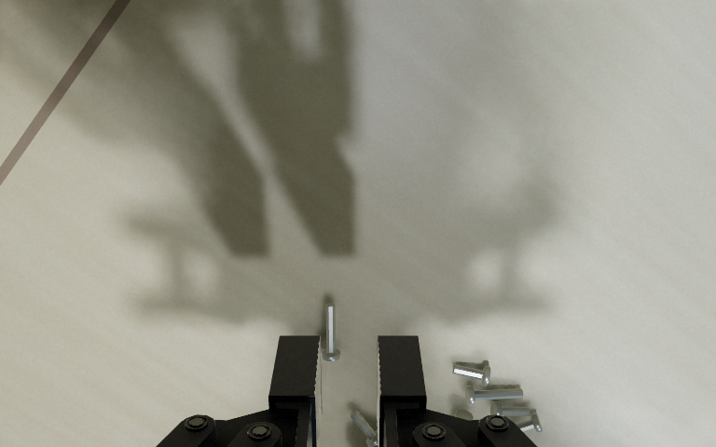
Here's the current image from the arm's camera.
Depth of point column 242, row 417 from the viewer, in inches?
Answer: About 5.0 in
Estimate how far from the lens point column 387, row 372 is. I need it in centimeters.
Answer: About 13.4 cm
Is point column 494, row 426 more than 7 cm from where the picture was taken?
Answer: Yes
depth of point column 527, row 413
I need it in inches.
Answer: About 7.0 in
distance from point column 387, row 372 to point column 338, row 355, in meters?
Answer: About 0.037 m
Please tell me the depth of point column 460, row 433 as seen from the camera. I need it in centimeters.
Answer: About 12.4 cm
